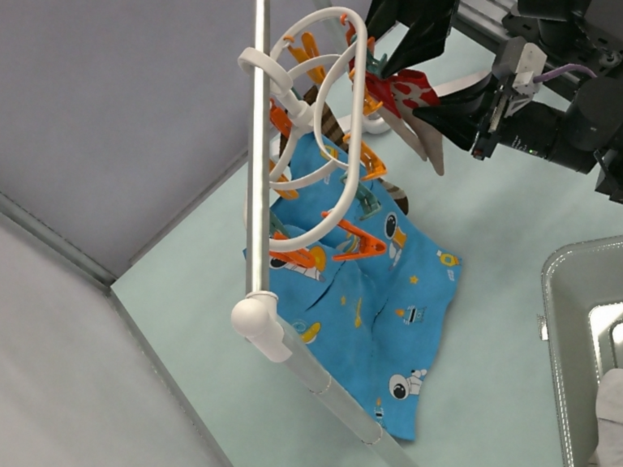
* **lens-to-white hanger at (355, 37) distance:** 85.6 centimeters
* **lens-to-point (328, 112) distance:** 100.0 centimeters
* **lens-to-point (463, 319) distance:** 109.5 centimeters
